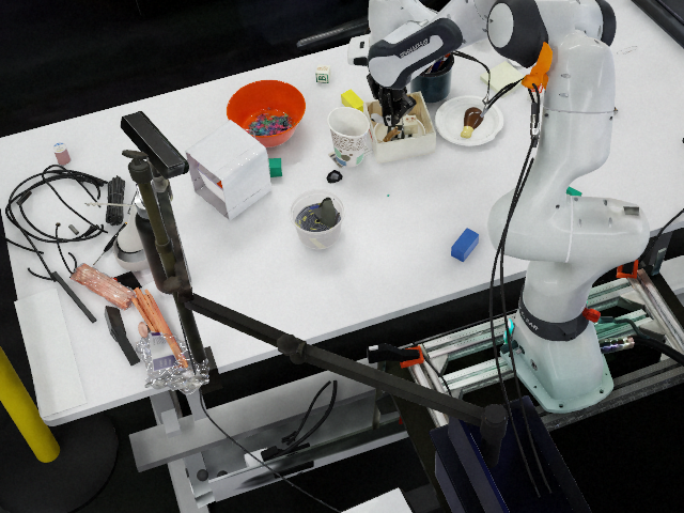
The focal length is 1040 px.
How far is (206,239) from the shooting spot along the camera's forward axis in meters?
2.17

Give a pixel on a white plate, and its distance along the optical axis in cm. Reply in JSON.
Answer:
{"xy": [453, 108], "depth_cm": 235.2}

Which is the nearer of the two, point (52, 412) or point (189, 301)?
point (189, 301)

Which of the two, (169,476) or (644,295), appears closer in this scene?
(644,295)

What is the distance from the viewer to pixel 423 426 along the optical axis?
6.271ft

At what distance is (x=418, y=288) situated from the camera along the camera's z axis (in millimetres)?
2075

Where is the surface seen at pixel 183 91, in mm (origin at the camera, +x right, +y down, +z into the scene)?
(-371, -386, 2434)

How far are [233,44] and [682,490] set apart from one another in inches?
93.96

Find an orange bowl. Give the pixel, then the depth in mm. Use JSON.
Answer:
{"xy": [281, 95], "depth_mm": 2359}

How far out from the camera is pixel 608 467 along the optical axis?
184.5 centimetres

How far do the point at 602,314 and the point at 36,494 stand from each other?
1507 millimetres

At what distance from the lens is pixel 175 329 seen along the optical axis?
2.04 m

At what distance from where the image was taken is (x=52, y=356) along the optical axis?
2015mm

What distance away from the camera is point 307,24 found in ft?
12.16

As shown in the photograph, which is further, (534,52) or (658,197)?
(658,197)

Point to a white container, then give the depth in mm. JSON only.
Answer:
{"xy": [238, 170], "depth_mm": 2110}

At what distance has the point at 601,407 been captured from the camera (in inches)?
74.73

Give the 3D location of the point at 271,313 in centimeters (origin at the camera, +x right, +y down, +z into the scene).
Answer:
(-13.8, 11.3, 205.5)

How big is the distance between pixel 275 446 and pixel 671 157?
1.05 metres

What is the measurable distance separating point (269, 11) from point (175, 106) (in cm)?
145.9
